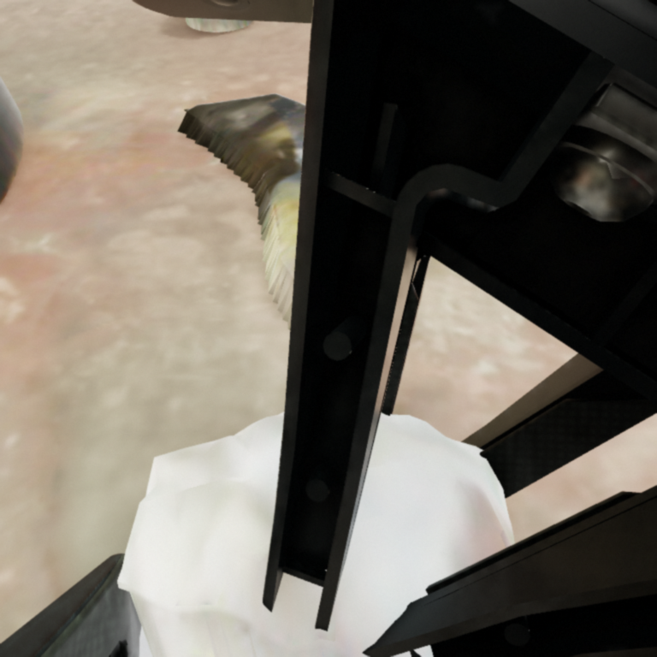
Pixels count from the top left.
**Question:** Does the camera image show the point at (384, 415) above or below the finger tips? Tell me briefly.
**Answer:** The point at (384, 415) appears above the finger tips in the camera image.

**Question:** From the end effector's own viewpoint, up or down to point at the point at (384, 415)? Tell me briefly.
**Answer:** Direction: up.

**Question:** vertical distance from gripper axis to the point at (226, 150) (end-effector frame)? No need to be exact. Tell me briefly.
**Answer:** Moving 0.05 m up aligns it.

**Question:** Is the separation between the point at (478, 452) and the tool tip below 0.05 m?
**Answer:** Yep

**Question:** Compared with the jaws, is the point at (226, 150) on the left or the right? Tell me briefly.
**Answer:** Left, as far as I can tell.

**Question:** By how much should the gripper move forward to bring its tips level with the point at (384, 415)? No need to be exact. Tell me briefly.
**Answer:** 0.02 m or so.

